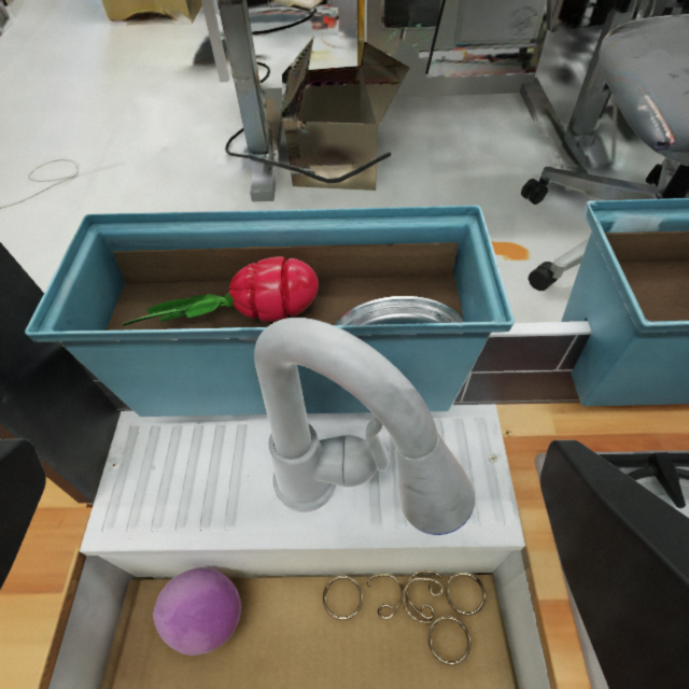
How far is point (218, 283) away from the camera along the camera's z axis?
0.342 meters

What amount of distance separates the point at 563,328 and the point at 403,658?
29.0 cm

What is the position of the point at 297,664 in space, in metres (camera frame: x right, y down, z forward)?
(-0.038, 0.259, 0.392)

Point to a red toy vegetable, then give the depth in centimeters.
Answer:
(251, 287), 29.9 centimeters

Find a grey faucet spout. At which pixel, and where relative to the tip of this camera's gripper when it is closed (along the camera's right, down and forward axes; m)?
[425, 484], offset (0.044, 0.041, 0.127)

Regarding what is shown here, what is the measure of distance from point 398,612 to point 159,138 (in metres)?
1.793

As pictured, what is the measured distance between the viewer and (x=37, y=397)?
1.027 feet

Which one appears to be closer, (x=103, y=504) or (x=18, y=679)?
(x=18, y=679)

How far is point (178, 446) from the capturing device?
0.403 meters

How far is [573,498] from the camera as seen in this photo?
72mm

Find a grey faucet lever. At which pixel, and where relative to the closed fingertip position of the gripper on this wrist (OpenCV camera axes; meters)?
(361,452), offset (0.020, 0.054, 0.249)

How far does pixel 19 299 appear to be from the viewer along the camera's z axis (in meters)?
0.299

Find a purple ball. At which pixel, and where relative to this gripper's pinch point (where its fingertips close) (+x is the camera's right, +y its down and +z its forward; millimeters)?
[191,619], offset (-107, 188, 284)

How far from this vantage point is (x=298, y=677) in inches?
15.21

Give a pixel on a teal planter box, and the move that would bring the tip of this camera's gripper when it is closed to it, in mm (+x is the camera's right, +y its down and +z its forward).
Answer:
(633,355), offset (184, -14, 210)

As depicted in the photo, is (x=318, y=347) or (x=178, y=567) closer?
(x=318, y=347)

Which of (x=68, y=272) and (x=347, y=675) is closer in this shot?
(x=68, y=272)

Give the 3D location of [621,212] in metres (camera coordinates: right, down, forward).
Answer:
(0.181, -0.086, 0.316)

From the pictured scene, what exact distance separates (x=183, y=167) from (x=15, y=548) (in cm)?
174.9

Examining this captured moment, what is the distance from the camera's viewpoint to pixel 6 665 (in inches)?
12.37

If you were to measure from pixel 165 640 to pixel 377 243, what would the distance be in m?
0.340

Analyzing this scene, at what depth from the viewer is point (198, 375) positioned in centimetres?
30.9
